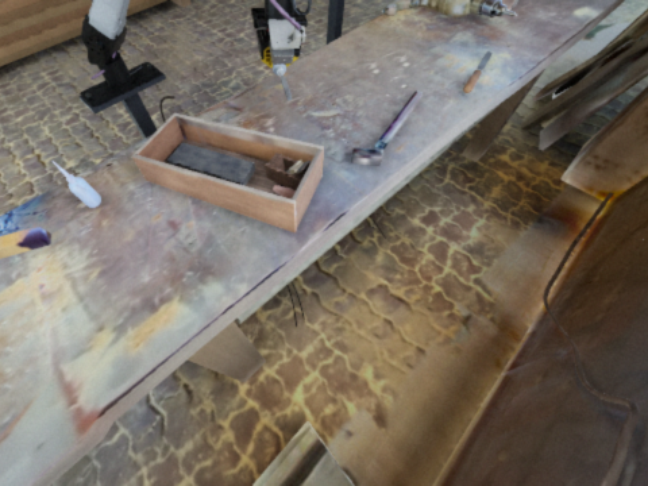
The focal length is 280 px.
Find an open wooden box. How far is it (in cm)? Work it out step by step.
Position in the image: (195, 130)
Endpoints: (213, 204), (240, 128)
Span in the image = sqrt((240 - 213)^2 + (204 - 128)^2) = 81 px
Real span: about 16.2 cm
Distance = focal length * real span / span in the image = 280 * 16.2 / 81 = 56.0 cm
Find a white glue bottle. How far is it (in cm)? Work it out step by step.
Position in the image: (83, 192)
Endpoints: (75, 182), (98, 205)
Span in the image = sqrt((98 - 75)^2 + (205 - 182)^2) = 33 px
Real span: about 5.9 cm
Distance = focal length * real span / span in the image = 280 * 5.9 / 33 = 50.1 cm
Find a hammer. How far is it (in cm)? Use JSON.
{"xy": [367, 157], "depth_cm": 57.1}
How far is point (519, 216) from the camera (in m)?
1.33
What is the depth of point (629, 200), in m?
1.16
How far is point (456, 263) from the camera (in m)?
1.22
